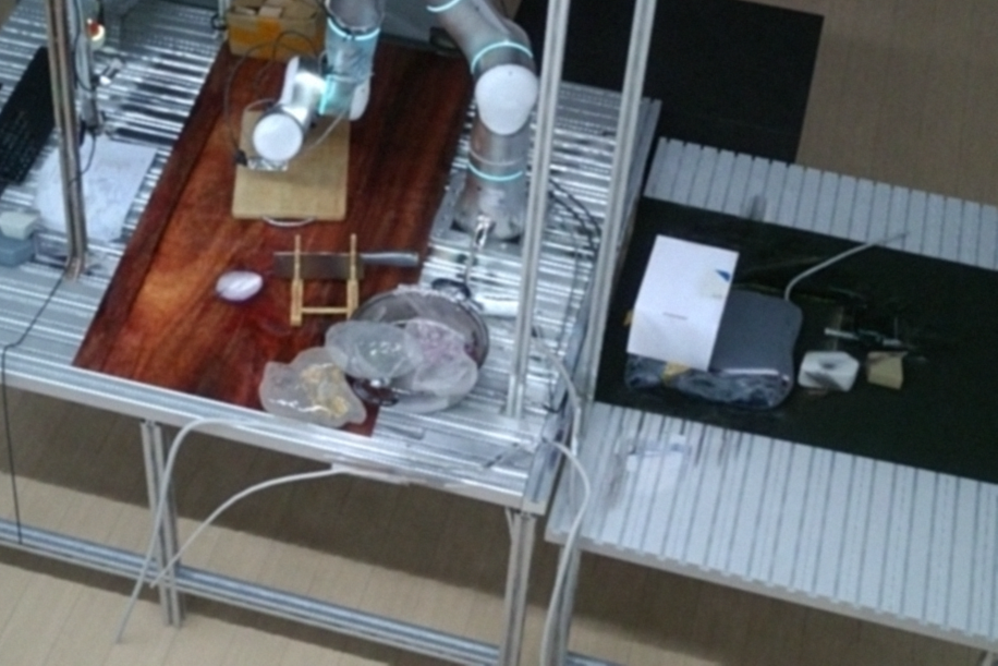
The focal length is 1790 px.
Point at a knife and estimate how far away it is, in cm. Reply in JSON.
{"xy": [331, 262], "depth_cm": 356.7}
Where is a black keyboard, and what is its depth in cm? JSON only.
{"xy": [15, 137], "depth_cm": 387.6}
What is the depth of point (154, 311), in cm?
354.8
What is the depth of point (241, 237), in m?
3.712
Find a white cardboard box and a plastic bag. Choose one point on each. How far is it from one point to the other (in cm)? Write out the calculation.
White cardboard box: at (701, 280), depth ≈ 355.9 cm
Plastic bag: at (289, 385), depth ≈ 333.1 cm
Difference in the image plane ≈ 82.3 cm
Depth difference = 355.9 - 333.1 = 22.8 cm
Straight-line distance = sqrt(difference in the image plane^2 + depth difference^2) = sqrt(82.3^2 + 22.8^2) = 85.4 cm
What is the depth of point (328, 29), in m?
3.425
